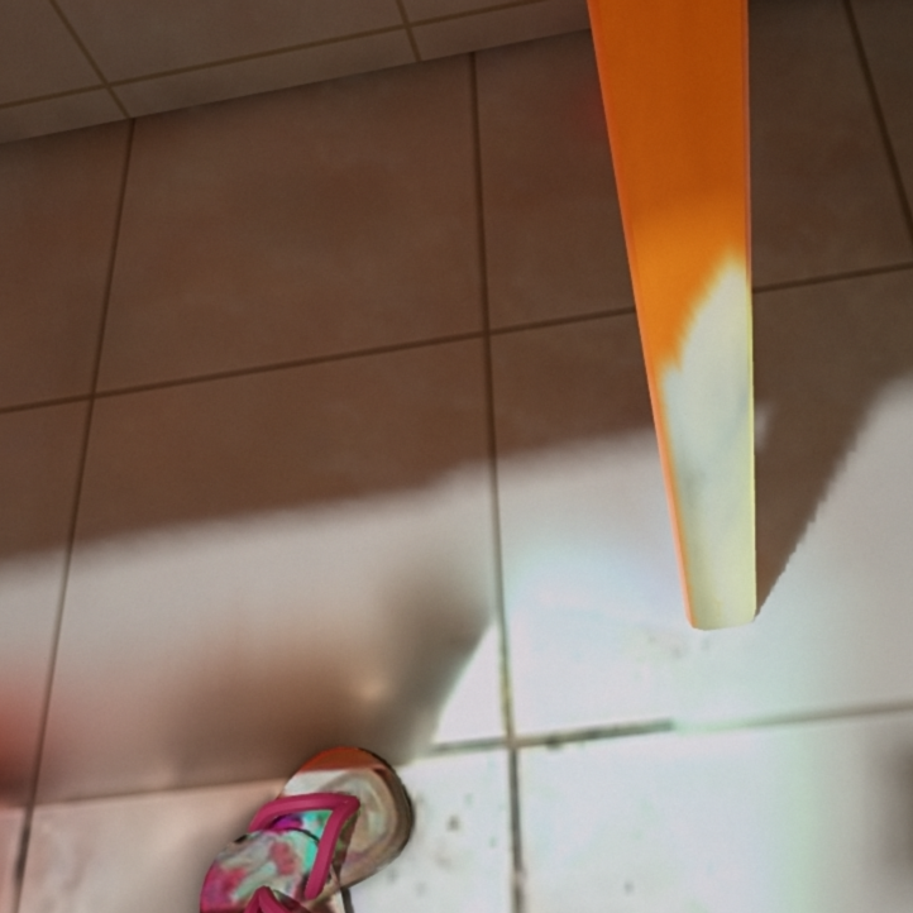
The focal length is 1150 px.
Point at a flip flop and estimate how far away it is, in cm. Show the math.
Position in the image: (347, 787)
Edge pixels: (294, 776), (381, 870)
Size in the image = sqrt((381 - 294)^2 + (870 - 776)^2) = 128 px
Physical size: about 9.3 cm
Distance from the camera = focal length * physical size / size in the image = 1150 * 9.3 / 128 = 83.6 cm
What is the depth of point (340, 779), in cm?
80.2
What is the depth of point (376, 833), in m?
0.780
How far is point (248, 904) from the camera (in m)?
0.746
